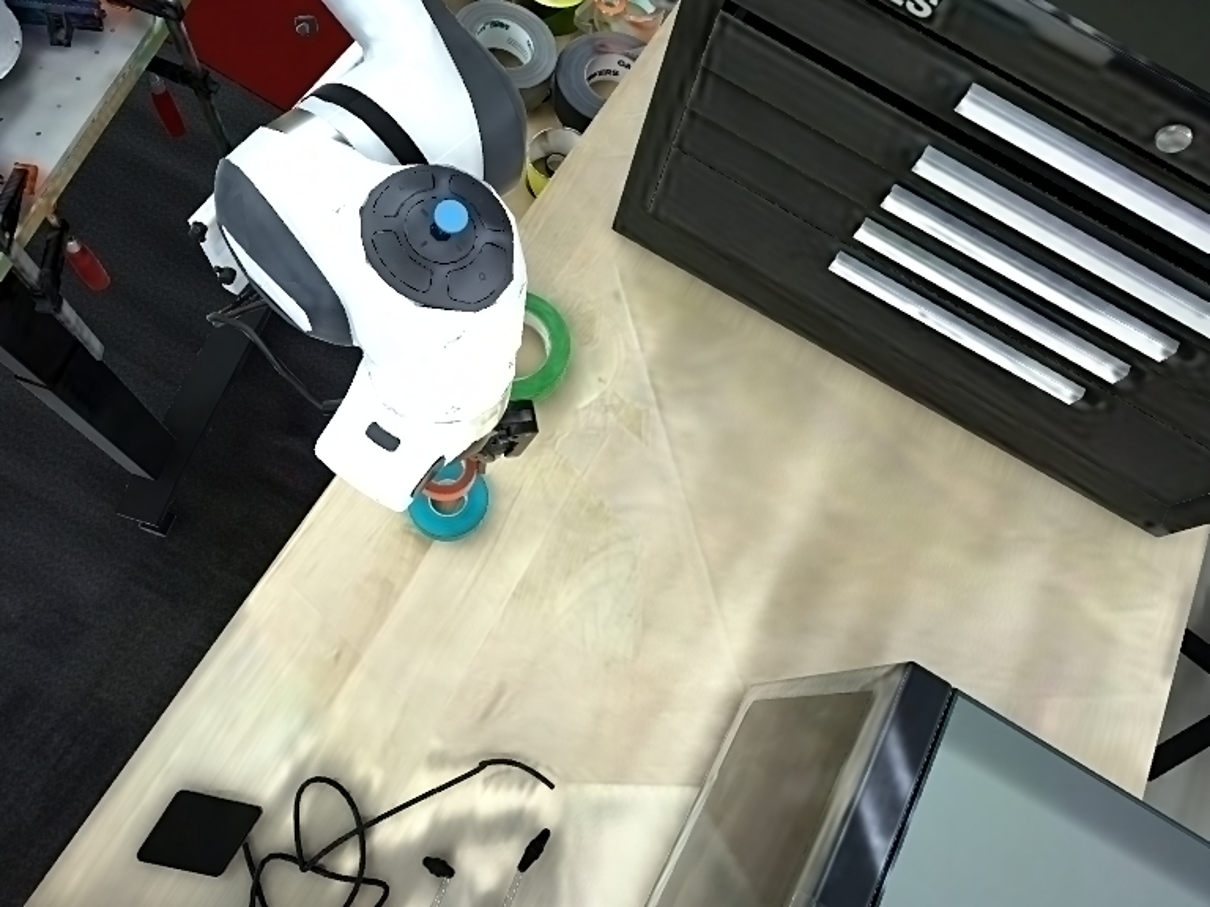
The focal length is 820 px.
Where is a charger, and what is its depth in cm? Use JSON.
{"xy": [202, 833], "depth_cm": 63.3}
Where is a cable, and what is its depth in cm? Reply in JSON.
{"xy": [484, 764], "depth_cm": 68.4}
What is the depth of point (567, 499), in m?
0.78
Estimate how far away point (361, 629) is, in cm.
71.1
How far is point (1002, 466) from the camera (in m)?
0.87
